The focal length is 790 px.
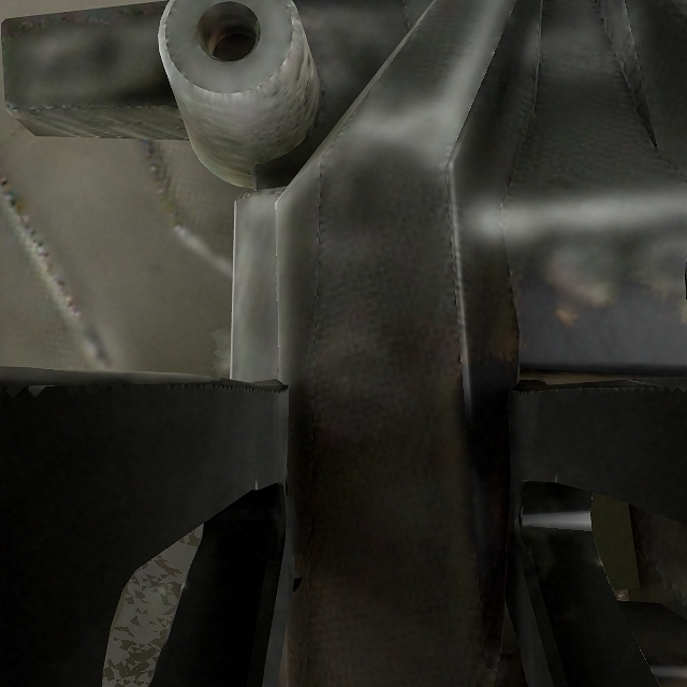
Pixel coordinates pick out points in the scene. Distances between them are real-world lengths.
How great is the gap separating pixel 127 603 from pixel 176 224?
8.9cm

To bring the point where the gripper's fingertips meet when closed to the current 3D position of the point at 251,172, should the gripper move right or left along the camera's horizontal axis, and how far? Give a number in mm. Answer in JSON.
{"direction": "left", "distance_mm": 17}

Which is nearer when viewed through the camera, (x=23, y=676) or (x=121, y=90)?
(x=23, y=676)

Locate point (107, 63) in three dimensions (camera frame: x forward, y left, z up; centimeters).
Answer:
(10.4, 3.1, 3.7)

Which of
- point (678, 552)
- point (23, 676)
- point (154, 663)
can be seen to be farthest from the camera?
point (154, 663)

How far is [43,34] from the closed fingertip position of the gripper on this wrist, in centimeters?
7.2

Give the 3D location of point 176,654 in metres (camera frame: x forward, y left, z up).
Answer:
(0.064, 0.013, -0.025)

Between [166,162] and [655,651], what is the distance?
0.502 ft

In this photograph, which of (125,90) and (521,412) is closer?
(521,412)

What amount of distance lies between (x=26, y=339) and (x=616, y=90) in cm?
14.8

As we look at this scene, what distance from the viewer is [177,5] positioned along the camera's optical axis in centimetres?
8.4

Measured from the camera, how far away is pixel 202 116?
0.089m

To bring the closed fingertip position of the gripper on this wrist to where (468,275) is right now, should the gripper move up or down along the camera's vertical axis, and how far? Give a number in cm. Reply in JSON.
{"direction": "up", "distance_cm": 1.7}

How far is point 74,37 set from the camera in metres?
0.105

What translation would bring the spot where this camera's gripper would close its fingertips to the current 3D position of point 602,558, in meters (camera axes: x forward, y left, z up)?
(0.016, -0.028, -0.017)

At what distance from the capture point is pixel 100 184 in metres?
0.189

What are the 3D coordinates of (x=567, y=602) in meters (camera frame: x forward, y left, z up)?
(0.067, -0.019, -0.022)

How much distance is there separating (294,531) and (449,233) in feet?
0.109

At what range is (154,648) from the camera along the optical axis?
0.182 m

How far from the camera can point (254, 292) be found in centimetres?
9.5

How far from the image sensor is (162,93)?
4.05 inches

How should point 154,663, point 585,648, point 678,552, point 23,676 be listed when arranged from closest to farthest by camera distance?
point 23,676, point 585,648, point 678,552, point 154,663

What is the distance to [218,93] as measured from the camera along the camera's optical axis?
0.274 feet

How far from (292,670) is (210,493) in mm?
47

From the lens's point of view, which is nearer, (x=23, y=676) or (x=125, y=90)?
(x=23, y=676)

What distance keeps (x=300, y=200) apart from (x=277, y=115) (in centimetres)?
1.3

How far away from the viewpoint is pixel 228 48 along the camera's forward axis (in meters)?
0.090
